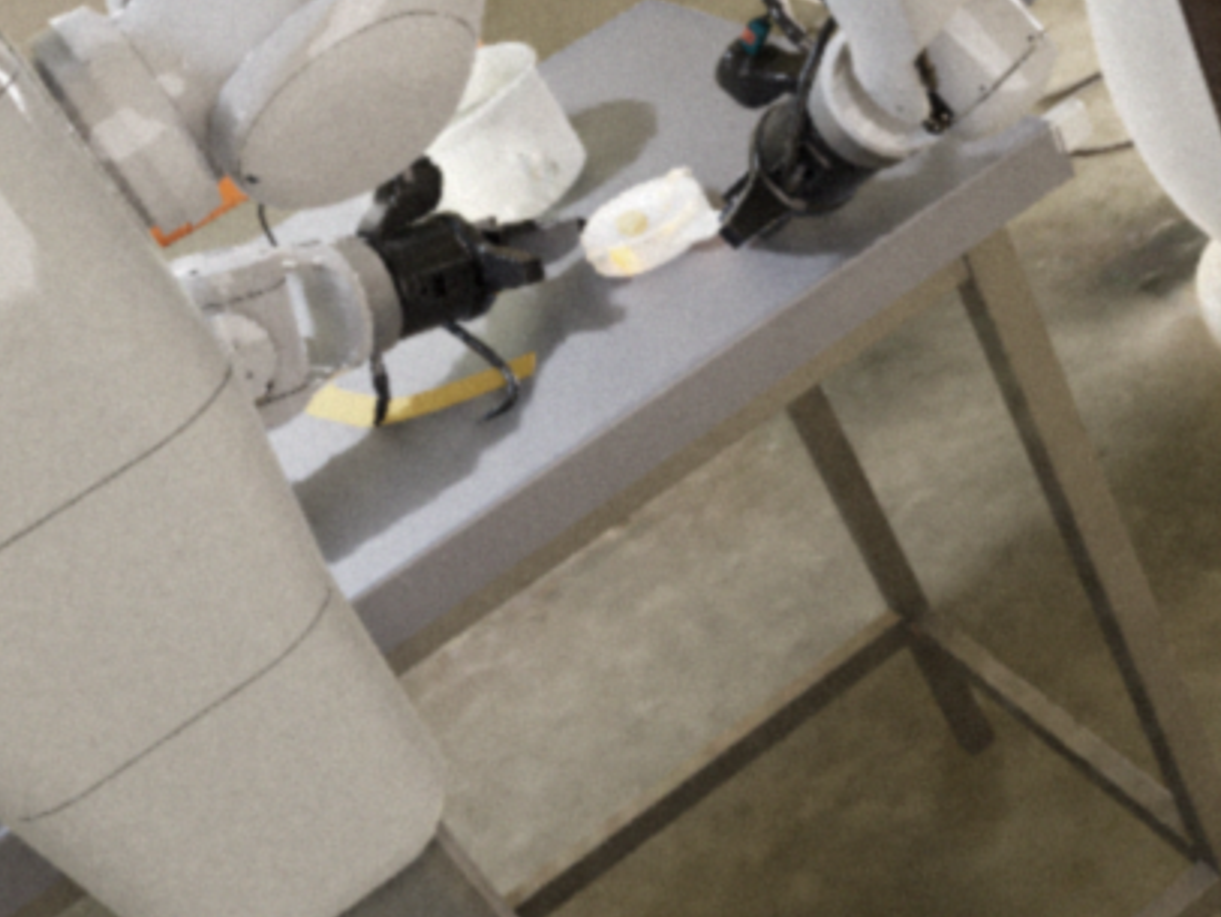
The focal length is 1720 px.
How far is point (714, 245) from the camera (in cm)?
113.8
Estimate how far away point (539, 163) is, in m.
1.287
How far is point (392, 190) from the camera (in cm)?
107.8
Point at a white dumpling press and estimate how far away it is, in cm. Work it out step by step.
Position in the image: (666, 214)
Edges: (586, 259), (703, 195)
Size in pixels = √((703 - 586)² + (259 - 195)²) = 133 px
Actual size ≈ 8.9 cm
Distance from the camera = focal length · actual size / size in pixels = 1720 · 8.9 / 133 = 115.1 cm
